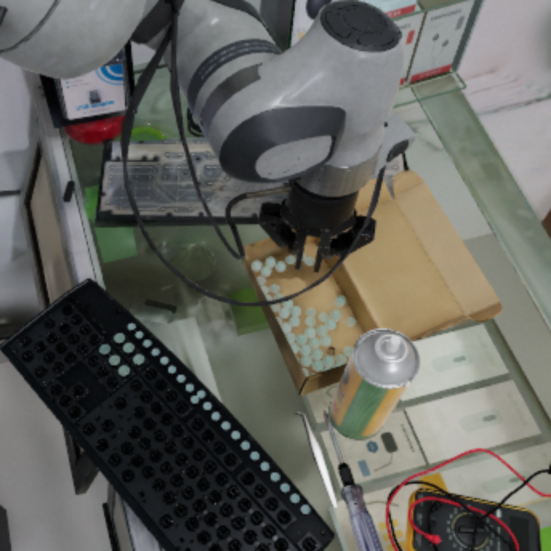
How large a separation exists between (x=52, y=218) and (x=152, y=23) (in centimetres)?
57.5

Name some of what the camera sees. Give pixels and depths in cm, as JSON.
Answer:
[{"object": "multimeter", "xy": [442, 519], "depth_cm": 76.0}]

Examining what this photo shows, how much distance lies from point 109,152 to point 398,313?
1.557 feet

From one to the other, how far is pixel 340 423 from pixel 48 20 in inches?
21.87

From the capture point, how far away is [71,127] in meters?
1.025

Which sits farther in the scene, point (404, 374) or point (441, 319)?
point (441, 319)

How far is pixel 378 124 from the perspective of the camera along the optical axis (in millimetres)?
651

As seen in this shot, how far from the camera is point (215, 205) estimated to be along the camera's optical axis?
986mm

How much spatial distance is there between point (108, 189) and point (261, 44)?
437 mm

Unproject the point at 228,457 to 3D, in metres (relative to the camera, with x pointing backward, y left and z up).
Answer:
(-0.794, 0.054, -0.205)

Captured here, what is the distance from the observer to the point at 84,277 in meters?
0.915

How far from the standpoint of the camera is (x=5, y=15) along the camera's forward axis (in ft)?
1.271

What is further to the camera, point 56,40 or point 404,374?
point 404,374

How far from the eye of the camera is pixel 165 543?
744mm

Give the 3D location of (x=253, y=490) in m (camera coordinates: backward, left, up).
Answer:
(-0.776, 0.025, -0.236)

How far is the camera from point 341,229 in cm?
81.7

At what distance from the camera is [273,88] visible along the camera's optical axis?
588 mm

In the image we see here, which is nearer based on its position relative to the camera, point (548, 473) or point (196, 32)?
point (196, 32)
